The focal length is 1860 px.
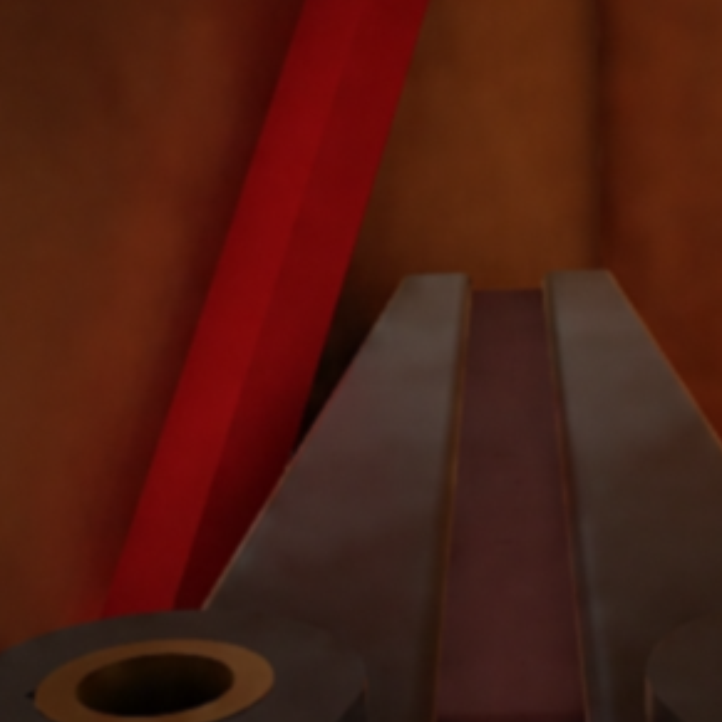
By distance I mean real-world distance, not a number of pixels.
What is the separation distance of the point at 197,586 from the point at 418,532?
2.6 centimetres

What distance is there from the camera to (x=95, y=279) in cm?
9.8

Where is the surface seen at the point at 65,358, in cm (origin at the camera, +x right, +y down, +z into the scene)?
(-1.5, 0.0, 9.6)

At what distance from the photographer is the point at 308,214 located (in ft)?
0.344

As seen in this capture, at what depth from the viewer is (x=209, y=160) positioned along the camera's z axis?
10.8 centimetres

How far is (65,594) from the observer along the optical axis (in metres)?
0.097

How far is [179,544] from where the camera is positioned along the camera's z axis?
9.7cm

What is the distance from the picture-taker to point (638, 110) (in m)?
0.161

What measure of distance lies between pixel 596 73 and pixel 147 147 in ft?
0.227

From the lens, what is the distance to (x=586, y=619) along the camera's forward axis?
0.209 feet

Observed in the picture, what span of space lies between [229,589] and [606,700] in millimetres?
17

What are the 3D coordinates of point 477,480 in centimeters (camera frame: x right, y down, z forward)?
(0.5, 0.5, 8.2)

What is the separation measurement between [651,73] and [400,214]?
0.130ft

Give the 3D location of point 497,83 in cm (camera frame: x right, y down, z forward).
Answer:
(1.0, -2.1, 14.3)

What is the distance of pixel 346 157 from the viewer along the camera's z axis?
0.107 metres

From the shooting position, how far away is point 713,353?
0.531 feet
